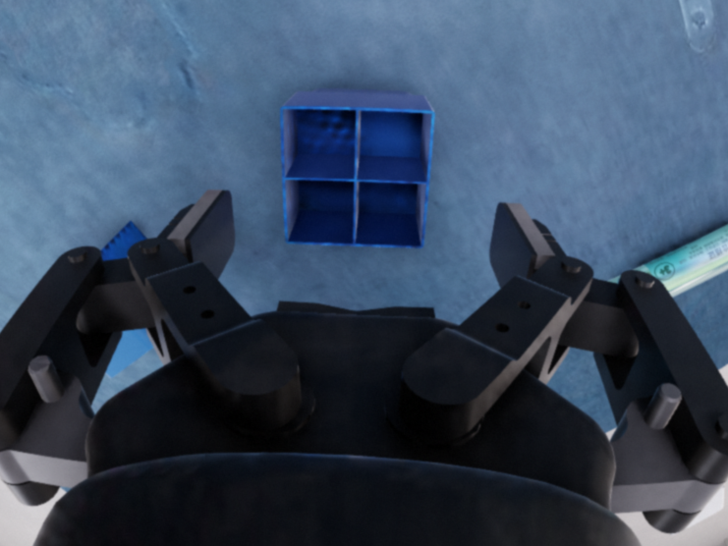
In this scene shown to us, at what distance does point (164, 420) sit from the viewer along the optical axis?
6.4 centimetres

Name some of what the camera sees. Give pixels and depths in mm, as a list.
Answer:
- blue box (351, 146): 226 mm

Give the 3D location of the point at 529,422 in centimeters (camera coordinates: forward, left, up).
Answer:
(6.6, -2.5, -2.3)

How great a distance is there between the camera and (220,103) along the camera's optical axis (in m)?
0.238

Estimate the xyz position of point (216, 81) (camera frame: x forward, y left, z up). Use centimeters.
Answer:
(23.2, 8.1, 10.2)

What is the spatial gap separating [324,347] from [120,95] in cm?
23.4

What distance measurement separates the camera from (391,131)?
22.1 cm

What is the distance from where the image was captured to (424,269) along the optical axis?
0.948 feet

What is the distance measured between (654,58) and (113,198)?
340 mm

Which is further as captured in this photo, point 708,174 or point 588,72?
point 708,174

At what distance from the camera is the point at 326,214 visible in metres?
0.241

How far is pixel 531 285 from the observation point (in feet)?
0.291

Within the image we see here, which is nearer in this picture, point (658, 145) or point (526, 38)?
point (526, 38)

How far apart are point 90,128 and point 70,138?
19 millimetres

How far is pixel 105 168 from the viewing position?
0.848ft

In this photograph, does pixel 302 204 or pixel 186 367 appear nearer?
pixel 186 367

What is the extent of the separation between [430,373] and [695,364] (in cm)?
5.5

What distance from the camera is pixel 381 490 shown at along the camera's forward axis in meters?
0.029
